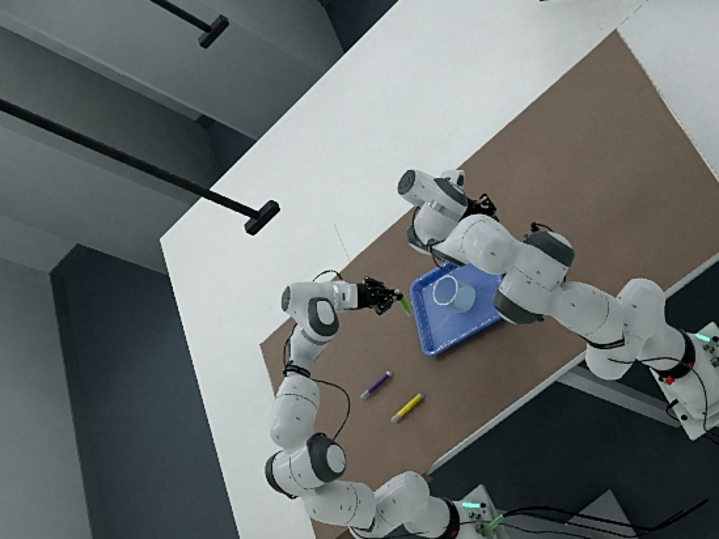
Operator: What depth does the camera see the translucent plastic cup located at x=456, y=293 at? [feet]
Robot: 10.4 feet
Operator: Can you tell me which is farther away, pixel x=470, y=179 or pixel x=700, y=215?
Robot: Pixel x=470, y=179
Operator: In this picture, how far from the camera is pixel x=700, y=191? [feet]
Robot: 9.3 feet
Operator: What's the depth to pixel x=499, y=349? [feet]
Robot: 10.2 feet
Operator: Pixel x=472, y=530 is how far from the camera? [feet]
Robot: 10.0 feet
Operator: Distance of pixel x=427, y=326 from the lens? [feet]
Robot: 10.9 feet
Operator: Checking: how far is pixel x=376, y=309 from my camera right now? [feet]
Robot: 10.0 feet
